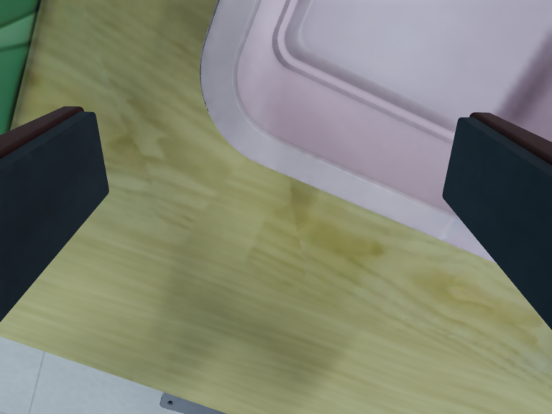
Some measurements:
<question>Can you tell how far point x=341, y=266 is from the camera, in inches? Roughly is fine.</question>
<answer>13 inches</answer>
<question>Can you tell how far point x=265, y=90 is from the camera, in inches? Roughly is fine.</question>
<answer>7 inches</answer>
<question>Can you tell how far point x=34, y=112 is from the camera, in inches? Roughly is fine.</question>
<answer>11 inches</answer>
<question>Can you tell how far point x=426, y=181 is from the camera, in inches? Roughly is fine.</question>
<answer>7 inches</answer>
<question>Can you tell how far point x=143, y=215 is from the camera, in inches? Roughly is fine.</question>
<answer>12 inches</answer>
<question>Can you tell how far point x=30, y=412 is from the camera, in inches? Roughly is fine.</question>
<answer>58 inches</answer>
